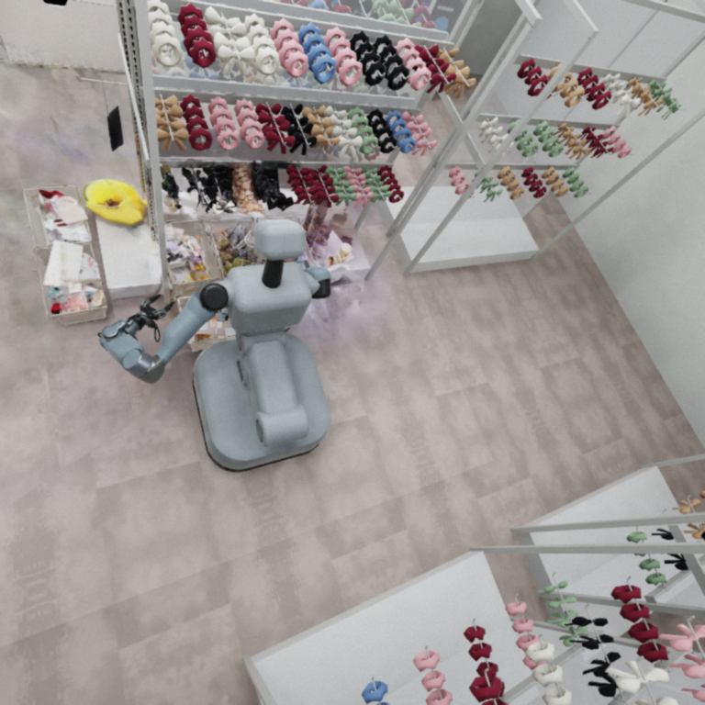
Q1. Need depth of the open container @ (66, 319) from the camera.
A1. Approximately 6.5 feet

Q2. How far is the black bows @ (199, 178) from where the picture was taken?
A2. Approximately 6.0 feet

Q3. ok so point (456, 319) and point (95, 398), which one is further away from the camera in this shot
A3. Point (456, 319)

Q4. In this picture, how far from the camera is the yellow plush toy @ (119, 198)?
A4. Approximately 7.3 feet

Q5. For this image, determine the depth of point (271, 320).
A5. Approximately 5.5 feet

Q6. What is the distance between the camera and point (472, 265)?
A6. Approximately 10.4 feet

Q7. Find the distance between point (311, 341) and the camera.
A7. Approximately 8.1 feet

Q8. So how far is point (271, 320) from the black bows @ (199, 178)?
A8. Approximately 2.4 feet

